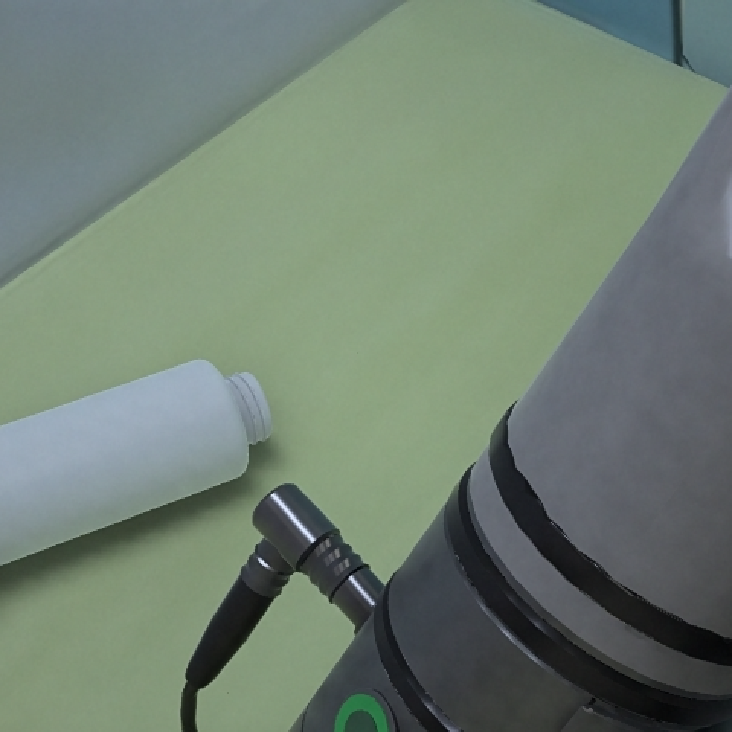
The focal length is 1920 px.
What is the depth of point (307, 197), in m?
0.760
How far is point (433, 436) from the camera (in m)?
0.666
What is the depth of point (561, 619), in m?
0.286
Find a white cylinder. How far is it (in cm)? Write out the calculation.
Location: (124, 435)
Endpoints: (89, 395), (132, 516)
Size in the image = √((132 − 89)² + (516 − 395)²) = 128 px
Physical size ≈ 4.2 cm
Distance = focal length × physical size / size in the image = 1920 × 4.2 / 128 = 63.0 cm
